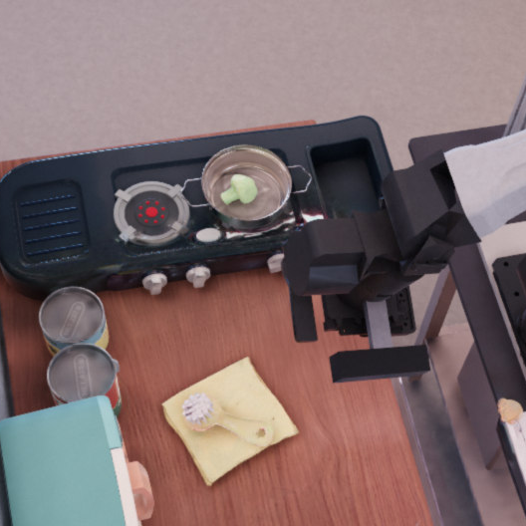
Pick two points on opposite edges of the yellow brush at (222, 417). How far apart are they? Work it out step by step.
True span: about 9.8 cm
Endpoints: (182, 407), (274, 430)
Span in pixels = sqrt((274 - 182)^2 + (430 - 407)^2) = 95 px
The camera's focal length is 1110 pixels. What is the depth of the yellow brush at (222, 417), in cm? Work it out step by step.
Distance from the camera = focal length * true span / span in pixels = 1110 * 9.8 / 95 = 114.5 cm
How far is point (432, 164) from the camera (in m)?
0.93
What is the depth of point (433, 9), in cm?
244.5
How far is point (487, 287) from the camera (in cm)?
130.4
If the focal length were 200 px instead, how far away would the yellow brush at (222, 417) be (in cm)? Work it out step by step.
Distance from the camera = focal length * true span / span in pixels = 200 * 9.8 / 95 = 20.6 cm
